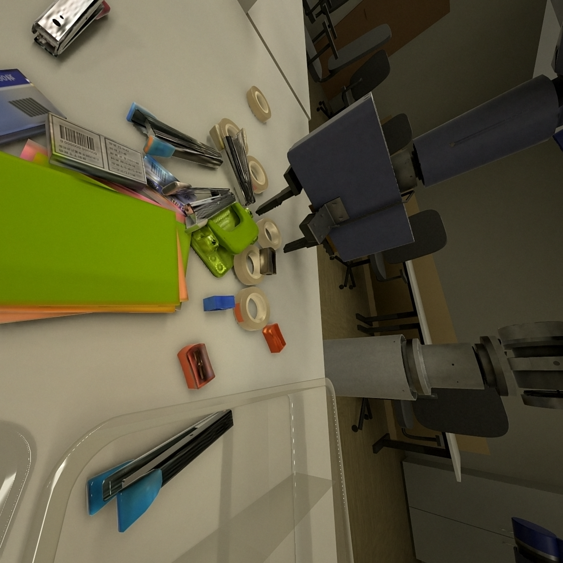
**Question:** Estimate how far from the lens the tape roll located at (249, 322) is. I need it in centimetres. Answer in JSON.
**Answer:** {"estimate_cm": 23.8}

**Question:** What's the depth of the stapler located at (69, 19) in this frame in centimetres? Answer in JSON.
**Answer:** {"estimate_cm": 15.3}

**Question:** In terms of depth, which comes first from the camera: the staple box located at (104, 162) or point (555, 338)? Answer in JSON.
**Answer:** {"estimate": "staple box located at (104, 162)"}

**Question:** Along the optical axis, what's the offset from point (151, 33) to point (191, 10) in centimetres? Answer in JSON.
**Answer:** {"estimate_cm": 6.5}

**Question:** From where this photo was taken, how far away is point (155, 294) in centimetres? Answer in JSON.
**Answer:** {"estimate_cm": 15.4}

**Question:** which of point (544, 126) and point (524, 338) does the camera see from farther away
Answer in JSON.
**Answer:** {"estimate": "point (524, 338)"}

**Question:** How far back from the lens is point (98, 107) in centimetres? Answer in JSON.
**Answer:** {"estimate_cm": 17.5}

